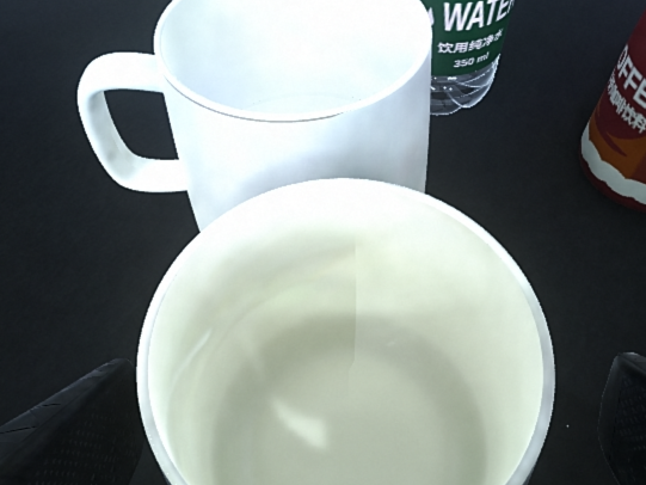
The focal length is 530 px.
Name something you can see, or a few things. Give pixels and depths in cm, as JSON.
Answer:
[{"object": "blue-gray mug", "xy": [356, 363], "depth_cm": 18.5}]

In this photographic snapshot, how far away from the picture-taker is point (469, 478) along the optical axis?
0.520 feet

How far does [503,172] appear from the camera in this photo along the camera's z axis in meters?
0.243

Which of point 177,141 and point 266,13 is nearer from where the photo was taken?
point 177,141

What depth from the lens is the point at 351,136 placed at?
14.5 cm

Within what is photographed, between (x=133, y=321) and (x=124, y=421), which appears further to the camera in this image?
(x=133, y=321)

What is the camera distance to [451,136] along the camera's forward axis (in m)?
0.258

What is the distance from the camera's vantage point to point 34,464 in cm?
8.1

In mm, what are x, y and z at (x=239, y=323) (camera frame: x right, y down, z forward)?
(-25, 24, 162)

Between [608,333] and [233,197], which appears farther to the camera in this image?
[608,333]

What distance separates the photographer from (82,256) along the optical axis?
225 mm

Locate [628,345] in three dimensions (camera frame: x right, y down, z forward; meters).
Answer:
(0.112, 0.038, 0.192)

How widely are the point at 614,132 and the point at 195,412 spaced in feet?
0.616

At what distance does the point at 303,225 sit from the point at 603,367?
0.414 ft

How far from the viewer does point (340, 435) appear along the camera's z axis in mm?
172

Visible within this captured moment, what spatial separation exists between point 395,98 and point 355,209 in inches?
1.37

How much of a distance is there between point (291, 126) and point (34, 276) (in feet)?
0.471

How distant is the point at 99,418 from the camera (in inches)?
3.90
